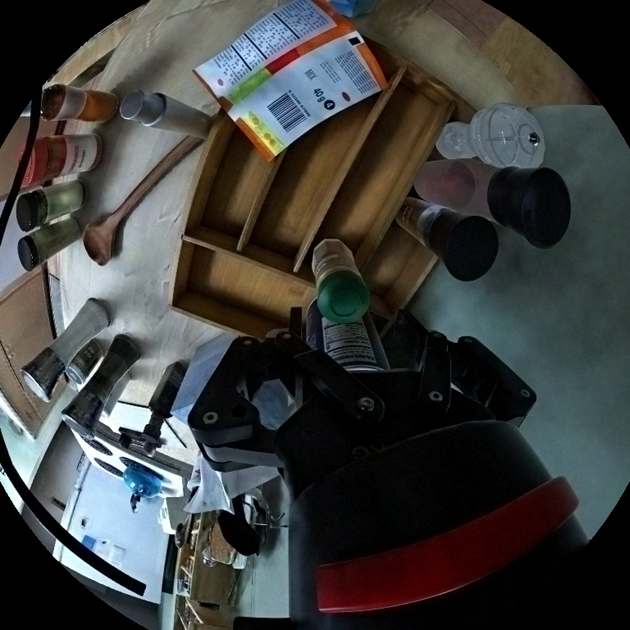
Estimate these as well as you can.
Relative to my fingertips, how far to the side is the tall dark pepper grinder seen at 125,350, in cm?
From here, 34.9 cm left.
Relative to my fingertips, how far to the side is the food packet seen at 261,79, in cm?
From here, 6.5 cm left.
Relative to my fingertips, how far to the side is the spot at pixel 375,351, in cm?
From here, 3.2 cm right.
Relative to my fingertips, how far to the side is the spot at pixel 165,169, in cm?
From here, 19.3 cm left.
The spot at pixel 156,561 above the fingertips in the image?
No.
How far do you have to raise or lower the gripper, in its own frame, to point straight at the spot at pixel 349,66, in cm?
The gripper should go 20.5 cm up.
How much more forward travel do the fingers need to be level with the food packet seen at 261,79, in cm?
Close to 4.6 cm.
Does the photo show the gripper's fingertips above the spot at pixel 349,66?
No.
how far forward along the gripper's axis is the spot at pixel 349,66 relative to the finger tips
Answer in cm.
About 4.4 cm, forward only.
